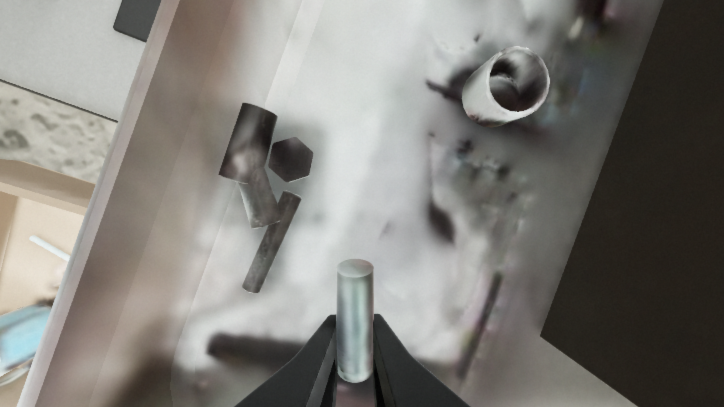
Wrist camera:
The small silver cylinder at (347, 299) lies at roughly 9.1 centimetres from the camera.
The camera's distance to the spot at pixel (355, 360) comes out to 9.7 centimetres.
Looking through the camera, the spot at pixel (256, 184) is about 11.2 centimetres away.
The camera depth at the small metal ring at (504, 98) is 13.0 centimetres.
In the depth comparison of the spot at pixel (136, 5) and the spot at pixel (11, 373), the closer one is the spot at pixel (136, 5).
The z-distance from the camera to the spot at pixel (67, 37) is 47.9 centimetres.
